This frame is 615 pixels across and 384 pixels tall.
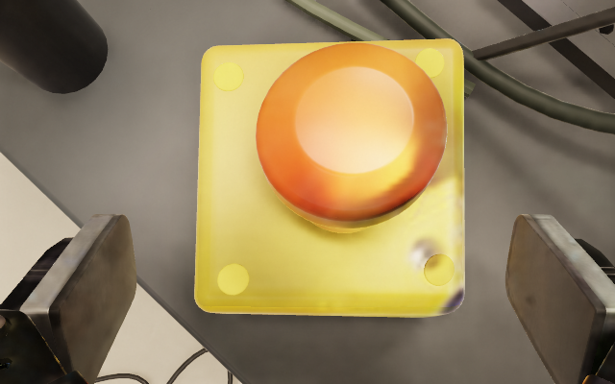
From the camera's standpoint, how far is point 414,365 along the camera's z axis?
191 millimetres

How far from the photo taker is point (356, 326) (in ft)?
0.63

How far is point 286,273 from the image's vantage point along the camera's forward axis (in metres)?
0.14

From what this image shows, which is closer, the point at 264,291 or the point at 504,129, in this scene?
the point at 264,291

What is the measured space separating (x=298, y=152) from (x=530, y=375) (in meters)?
0.13

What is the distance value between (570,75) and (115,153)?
16.6 cm

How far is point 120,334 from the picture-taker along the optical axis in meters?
0.93

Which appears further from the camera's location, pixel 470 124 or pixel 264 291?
pixel 470 124

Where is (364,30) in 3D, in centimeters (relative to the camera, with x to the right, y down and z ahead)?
(2.0, -5.8, 20.1)

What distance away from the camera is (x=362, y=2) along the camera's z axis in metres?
0.21

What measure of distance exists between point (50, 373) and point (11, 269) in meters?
0.99

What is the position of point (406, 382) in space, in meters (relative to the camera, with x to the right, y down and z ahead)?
(0.034, 0.064, 0.190)

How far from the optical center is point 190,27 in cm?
20.7

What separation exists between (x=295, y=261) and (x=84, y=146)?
0.10 metres

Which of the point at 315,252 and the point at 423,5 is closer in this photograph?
the point at 315,252

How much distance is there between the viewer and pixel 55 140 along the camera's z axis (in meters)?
0.20

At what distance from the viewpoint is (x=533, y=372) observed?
190 millimetres

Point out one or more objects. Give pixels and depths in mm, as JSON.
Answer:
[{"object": "stop button", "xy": [290, 203], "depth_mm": 114}]
